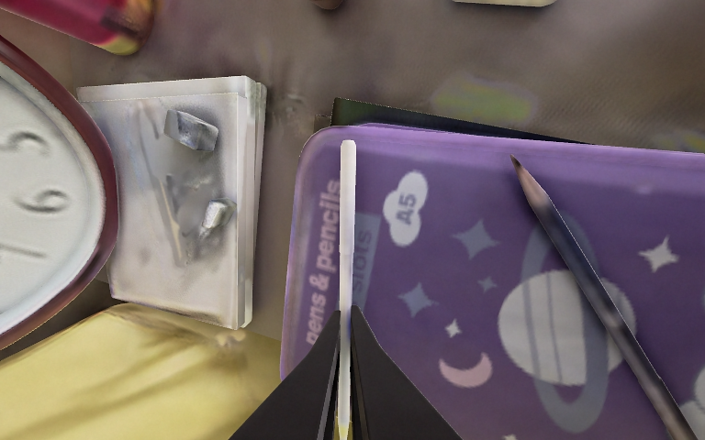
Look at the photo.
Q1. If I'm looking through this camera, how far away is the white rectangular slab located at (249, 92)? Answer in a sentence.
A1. The range from the camera to the white rectangular slab located at (249, 92) is 19.2 centimeters.

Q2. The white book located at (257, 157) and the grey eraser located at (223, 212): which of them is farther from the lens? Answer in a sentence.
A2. Ranking the white book located at (257, 157) and the grey eraser located at (223, 212) by depth, the farther comes out as the white book.

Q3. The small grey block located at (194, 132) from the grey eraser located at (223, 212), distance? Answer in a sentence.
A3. A straight line from the small grey block located at (194, 132) to the grey eraser located at (223, 212) would be 6.0 centimeters long.

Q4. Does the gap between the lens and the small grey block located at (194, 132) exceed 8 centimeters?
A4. yes

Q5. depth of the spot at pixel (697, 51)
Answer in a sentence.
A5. The distance from the camera to the spot at pixel (697, 51) is 14.4 centimeters.

